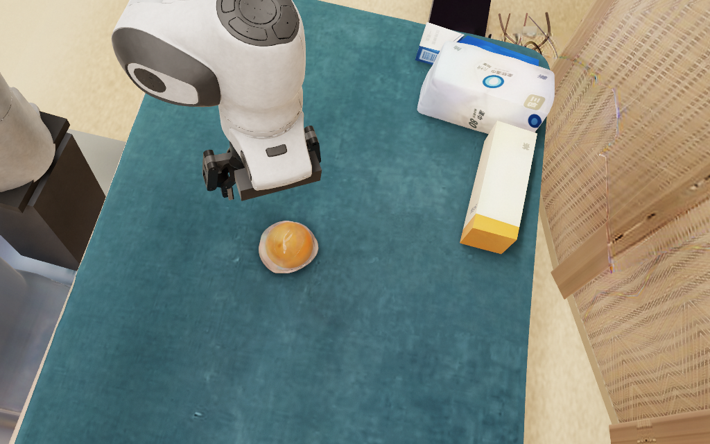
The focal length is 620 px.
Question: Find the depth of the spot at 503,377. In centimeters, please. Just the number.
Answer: 95.9

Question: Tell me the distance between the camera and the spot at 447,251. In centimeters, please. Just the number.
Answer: 103.3

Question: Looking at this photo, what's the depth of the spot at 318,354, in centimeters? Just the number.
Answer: 93.8

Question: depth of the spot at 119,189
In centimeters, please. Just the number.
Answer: 100.7

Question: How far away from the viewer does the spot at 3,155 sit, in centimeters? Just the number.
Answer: 91.1

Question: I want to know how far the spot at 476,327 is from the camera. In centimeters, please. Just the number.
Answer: 98.6

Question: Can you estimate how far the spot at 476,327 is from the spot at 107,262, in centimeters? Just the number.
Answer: 58.2

